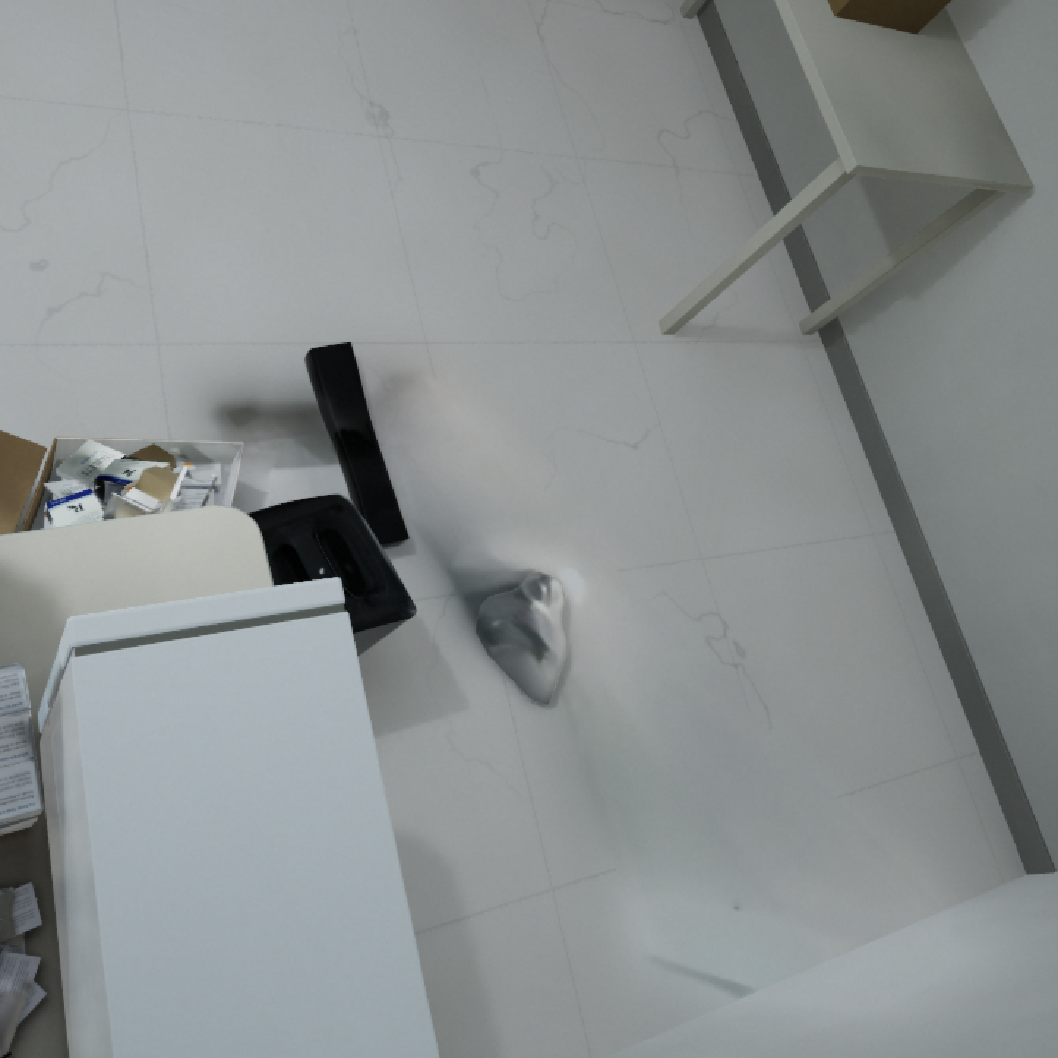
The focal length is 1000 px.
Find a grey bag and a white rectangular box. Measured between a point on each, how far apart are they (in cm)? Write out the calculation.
Grey bag: pixel (515, 624), depth ≈ 208.4 cm
White rectangular box: pixel (215, 1045), depth ≈ 62.5 cm
Gap in the image plane ≈ 16.4 cm
Depth gap = 208.4 − 62.5 = 145.9 cm
Distance = √(gap in the image plane² + depth gap²) = √(16.4² + 145.9²) = 146.8 cm
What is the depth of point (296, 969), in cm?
66.2
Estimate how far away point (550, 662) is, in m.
2.083
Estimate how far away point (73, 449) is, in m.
1.775
